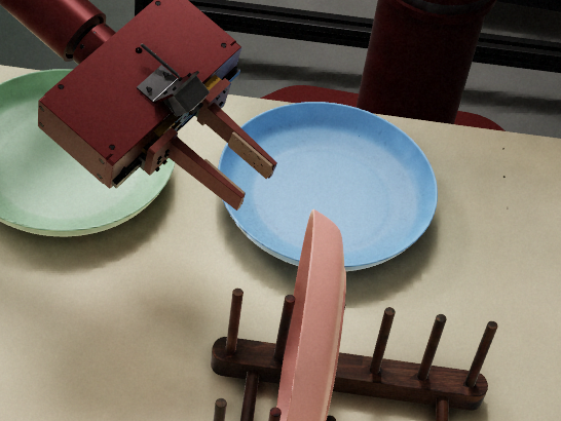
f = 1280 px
Need to know the nearer one: pixel (119, 226) or pixel (50, 102).
pixel (50, 102)
Is the distance from the camera to the wooden dish rack near (423, 383) greater than the distance to pixel (526, 168)?
No.
Checking: how far is pixel (57, 61) from my camera right now? Give it in centimeters.
235.0
Distance from camera to pixel (187, 402): does it exceed 230cm?
No.
Pixel (19, 92) — depth? Give it in centimeters.
116.1
